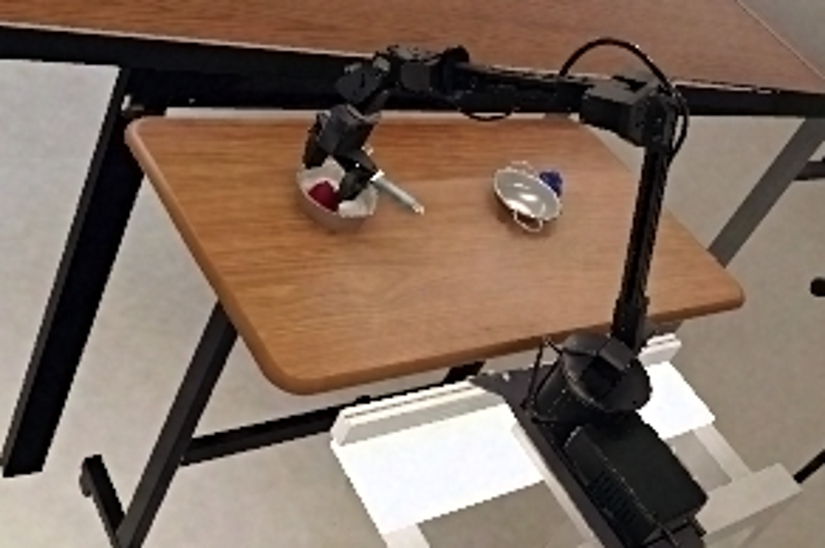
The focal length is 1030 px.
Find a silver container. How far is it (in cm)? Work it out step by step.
Position in the image: (521, 196)
Edge pixels: (501, 169), (545, 220)
Apparent size = √((545 - 501)² + (220 - 169)²) = 67 px
True size ≈ 8.7 cm
Distance from the camera = focal length · true size / apparent size = 1030 · 8.7 / 67 = 133.7 cm
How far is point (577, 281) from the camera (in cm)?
127.1
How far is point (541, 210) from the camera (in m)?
1.347
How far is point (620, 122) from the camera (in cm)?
88.6
